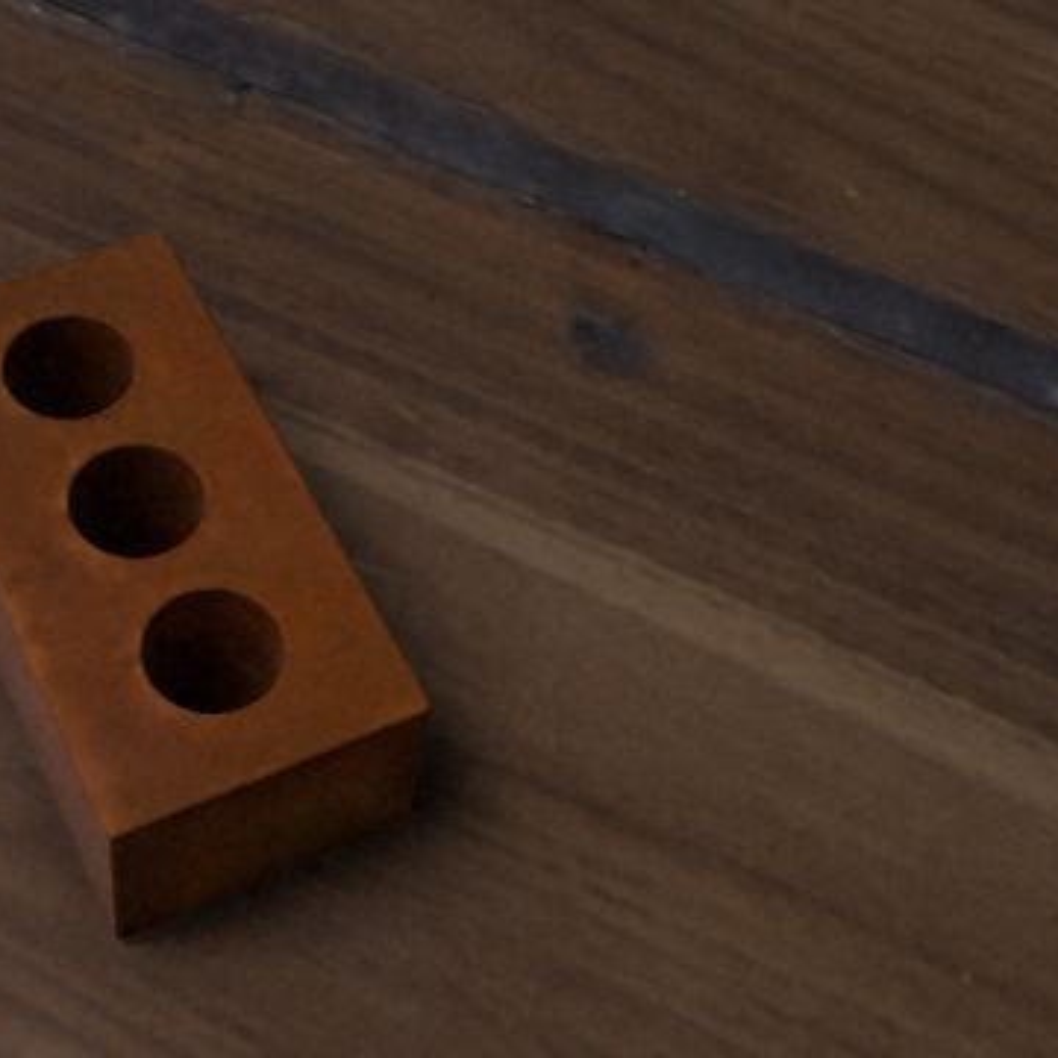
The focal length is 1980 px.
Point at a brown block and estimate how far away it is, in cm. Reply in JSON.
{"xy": [107, 548], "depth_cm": 32.4}
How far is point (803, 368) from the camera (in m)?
0.366
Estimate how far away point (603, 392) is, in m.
0.361
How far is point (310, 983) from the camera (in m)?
0.297
